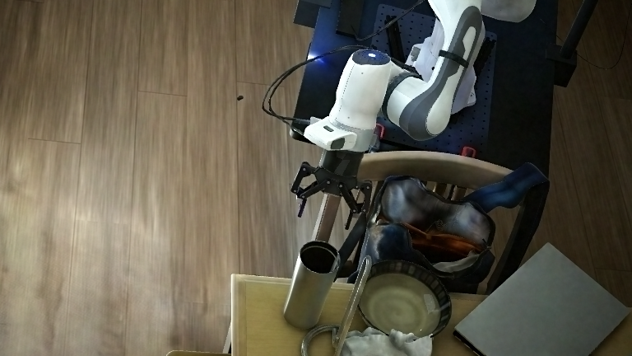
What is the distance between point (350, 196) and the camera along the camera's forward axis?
255.6 centimetres

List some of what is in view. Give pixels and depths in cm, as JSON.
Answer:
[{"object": "steel paper towel holder", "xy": [364, 269], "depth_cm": 247.8}, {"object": "silver laptop", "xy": [577, 316], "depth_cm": 283.1}, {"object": "steel tumbler", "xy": [304, 306], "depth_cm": 263.8}]

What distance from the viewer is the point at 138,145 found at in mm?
3956

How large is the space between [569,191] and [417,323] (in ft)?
5.177

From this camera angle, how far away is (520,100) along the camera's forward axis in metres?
3.248

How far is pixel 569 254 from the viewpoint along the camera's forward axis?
4.025 m

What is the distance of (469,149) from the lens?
10.060 feet

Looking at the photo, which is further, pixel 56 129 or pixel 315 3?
pixel 56 129

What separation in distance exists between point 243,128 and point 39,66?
2.105 ft

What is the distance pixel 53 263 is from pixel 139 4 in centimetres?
107.7

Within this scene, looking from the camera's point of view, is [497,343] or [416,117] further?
[497,343]

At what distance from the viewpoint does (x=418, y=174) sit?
2.949m

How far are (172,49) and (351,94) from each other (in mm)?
1876

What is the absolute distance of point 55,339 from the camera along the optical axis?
346.7cm

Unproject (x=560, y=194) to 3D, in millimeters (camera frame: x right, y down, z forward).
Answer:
(755, 52, 4179)

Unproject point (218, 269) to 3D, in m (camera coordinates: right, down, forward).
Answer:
(-0.268, 0.252, 3.720)

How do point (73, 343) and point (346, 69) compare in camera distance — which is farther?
point (73, 343)

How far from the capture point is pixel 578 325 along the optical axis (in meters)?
2.816
